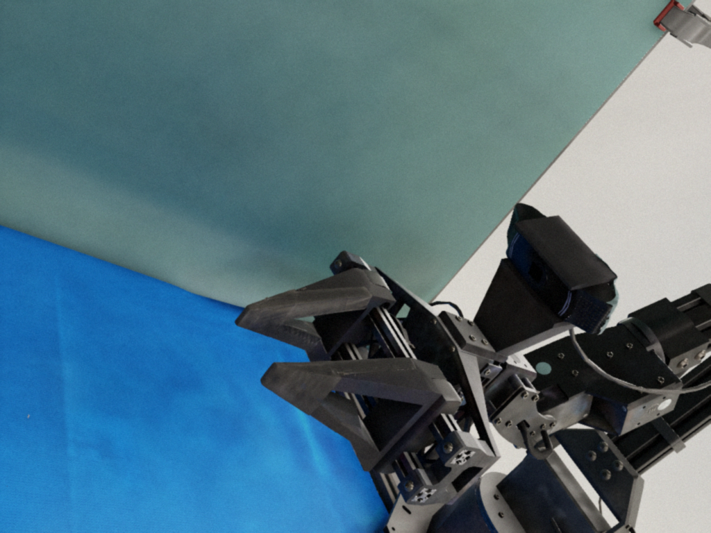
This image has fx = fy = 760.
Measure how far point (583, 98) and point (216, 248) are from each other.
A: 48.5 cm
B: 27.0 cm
A: 48.5 cm

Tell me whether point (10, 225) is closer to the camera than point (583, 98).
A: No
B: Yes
B: Yes

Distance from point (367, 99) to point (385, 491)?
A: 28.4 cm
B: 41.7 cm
B: 41.7 cm

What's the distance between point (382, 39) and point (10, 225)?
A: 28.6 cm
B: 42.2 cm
B: 42.2 cm

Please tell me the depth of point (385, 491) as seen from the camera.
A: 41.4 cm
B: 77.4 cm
B: 77.4 cm

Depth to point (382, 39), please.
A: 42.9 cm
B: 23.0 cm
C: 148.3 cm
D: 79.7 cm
D: 79.7 cm

